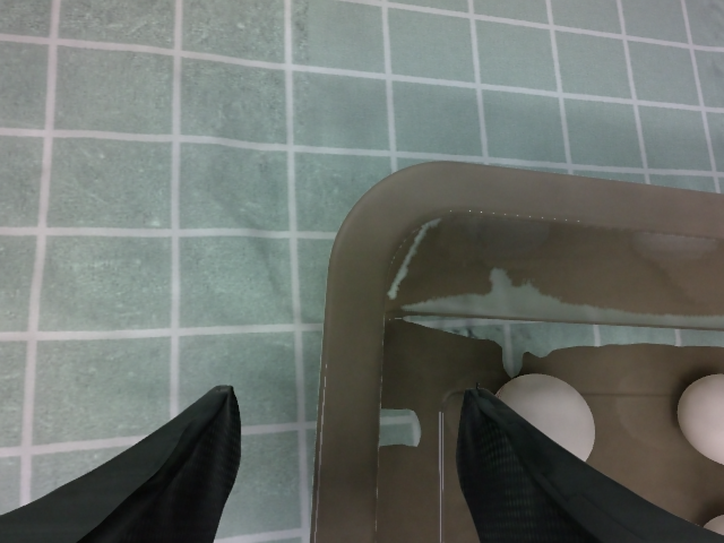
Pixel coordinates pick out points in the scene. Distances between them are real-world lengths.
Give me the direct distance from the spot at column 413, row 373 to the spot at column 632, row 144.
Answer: 7.0 in
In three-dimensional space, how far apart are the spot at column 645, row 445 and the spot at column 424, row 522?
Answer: 4.5 in
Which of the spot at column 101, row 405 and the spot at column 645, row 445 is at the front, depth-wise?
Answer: the spot at column 101, row 405
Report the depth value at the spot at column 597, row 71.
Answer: 10.4 in
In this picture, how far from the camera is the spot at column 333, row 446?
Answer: 4.2 in
